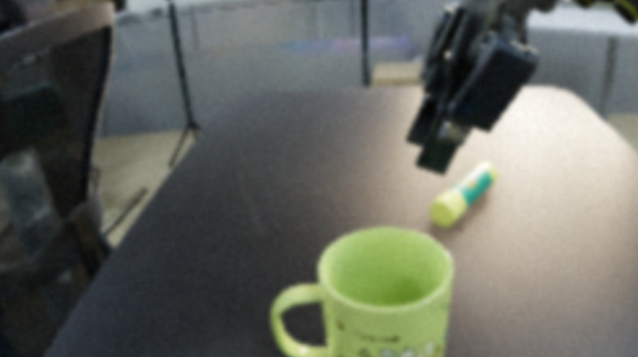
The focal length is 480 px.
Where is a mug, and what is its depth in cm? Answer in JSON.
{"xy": [371, 316], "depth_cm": 27.1}
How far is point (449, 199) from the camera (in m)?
0.50
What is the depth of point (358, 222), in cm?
52.4
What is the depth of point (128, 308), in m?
0.41
